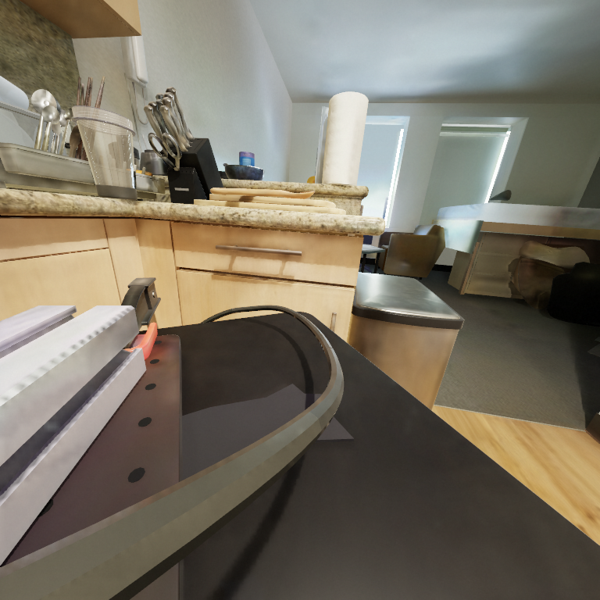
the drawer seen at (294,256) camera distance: 54 centimeters
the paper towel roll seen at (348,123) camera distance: 80 centimeters
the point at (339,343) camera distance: 21 centimeters
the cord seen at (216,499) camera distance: 2 centimeters
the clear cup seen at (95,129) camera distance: 45 centimeters
